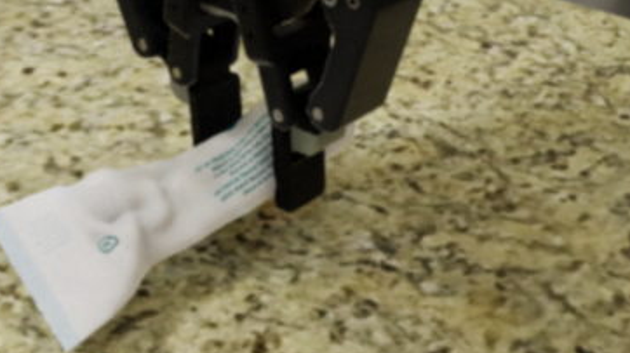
Operator: What's the camera's distance to point 105,53? Measure in cm. Format: JSON
Robot: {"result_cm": 57.7}
Operator: So is point 33,235 further from the camera than 20 cm, would you say? Format: JSON
Robot: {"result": true}
Operator: What distance is point 188,101 from the camera at? Measure in cm. Format: JSON
Robot: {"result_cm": 43.7}
Operator: From this vantage point, how far off is point 49,80? Measure in cm. Format: JSON
Robot: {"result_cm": 55.2}
Operator: How far from the camera would you say point 28,317 is? Measure in cm. Format: JSON
Robot: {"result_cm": 40.2}
Operator: Point 251,233 — depth? Measure in cm. Format: JSON
Robot: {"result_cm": 44.4}
Operator: Estimate the distance that separates point 251,233 and point 371,306. Measure in cm. Format: JSON
Robot: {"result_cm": 6.4}
Operator: What's the depth of point 371,306 in this frame? Measure in cm. Format: JSON
Robot: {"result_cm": 40.6}
